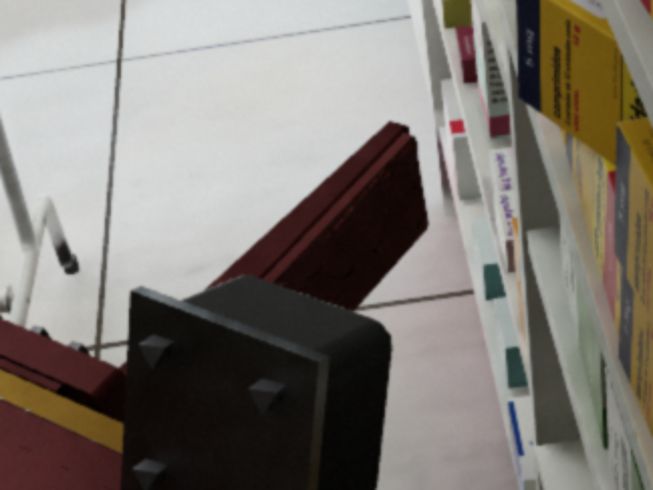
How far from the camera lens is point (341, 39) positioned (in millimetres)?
1965

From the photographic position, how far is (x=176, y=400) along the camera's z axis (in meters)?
0.18

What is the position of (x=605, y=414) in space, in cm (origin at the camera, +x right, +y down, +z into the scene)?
(12.4, 7.5, 70.9)

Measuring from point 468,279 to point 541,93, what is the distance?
3.228ft

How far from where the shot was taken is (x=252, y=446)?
0.584 ft

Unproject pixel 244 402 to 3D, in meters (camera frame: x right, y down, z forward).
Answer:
(-0.009, 0.017, 0.177)

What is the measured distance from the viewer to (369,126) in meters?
1.80

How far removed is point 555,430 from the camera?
0.95m

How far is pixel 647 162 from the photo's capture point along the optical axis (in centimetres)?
48.0

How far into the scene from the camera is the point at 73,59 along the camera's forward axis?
6.607 feet

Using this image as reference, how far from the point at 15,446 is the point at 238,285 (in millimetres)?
45

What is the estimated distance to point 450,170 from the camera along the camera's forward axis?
152.4 cm

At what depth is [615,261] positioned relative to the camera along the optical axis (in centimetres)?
56.4

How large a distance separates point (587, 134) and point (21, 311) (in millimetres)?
939

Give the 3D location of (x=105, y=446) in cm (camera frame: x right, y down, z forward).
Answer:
(-2.9, 2.7, 21.2)

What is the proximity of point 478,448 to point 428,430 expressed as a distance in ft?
0.17
